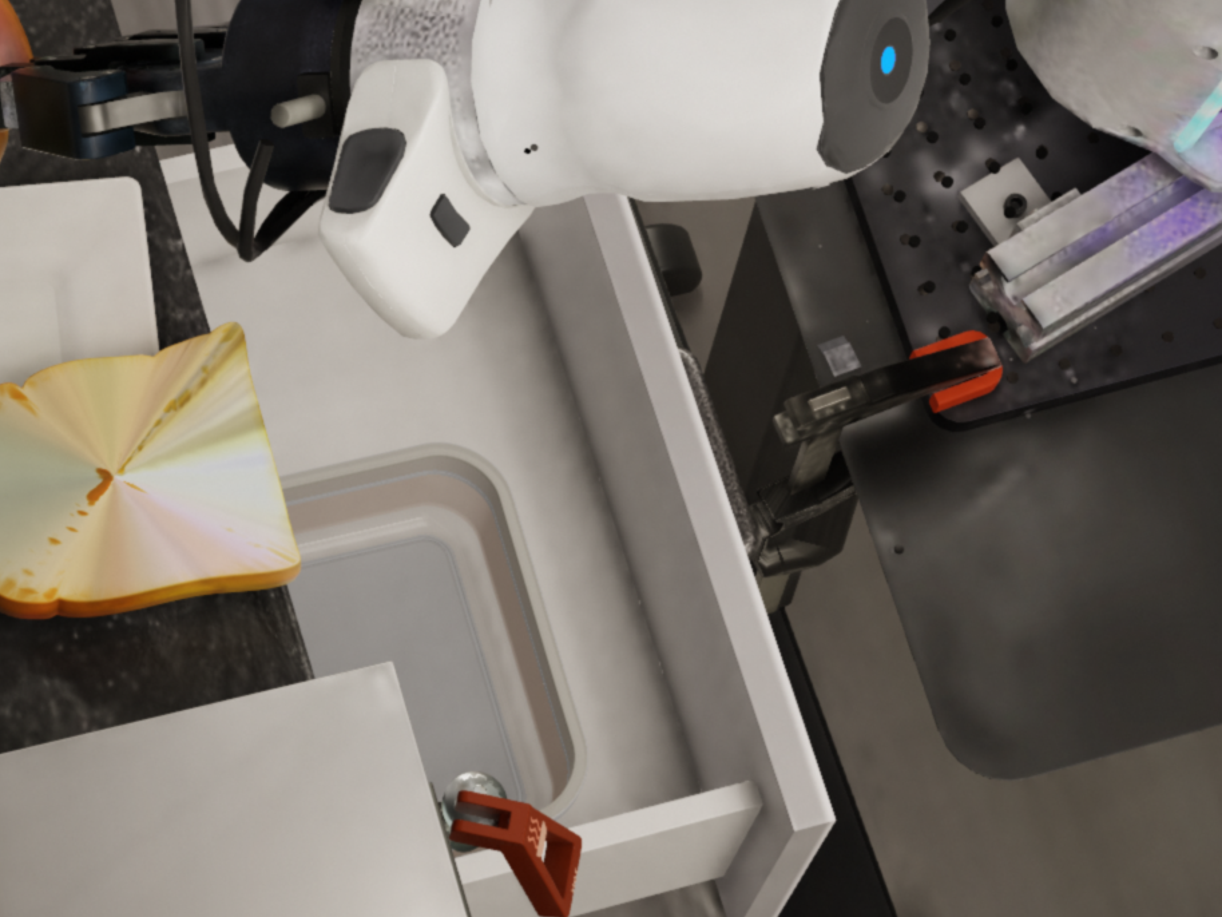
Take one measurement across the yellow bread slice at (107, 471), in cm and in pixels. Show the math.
Physical size ≈ 10.5 cm
Opposite edges: (80, 359), (140, 608)
Size in the image = √((140 - 80)² + (608 - 359)²) = 256 px
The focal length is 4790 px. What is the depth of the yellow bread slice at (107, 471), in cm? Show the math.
Distance = focal length · physical size / size in the image = 4790 · 10.5 / 256 = 196.5 cm
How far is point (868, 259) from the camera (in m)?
2.18
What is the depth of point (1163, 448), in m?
2.16
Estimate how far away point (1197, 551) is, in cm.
214.2
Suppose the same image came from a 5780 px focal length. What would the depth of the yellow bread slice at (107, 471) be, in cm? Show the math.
Distance = focal length · physical size / size in the image = 5780 · 10.5 / 256 = 237.1 cm
